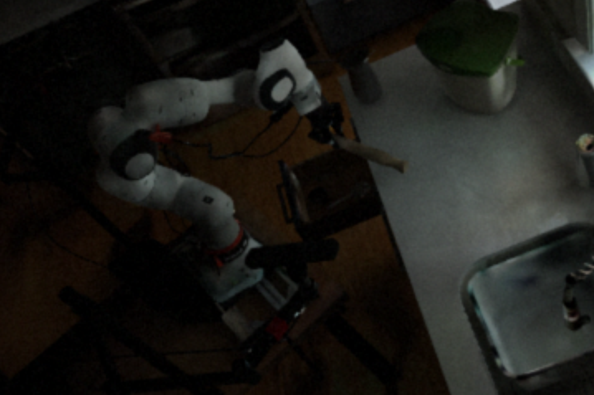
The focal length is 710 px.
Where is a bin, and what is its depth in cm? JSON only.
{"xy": [475, 42], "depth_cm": 187.0}
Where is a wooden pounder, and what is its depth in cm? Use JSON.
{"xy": [388, 159], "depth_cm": 194.0}
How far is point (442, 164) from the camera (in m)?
1.979
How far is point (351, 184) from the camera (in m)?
2.441
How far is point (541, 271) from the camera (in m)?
1.854
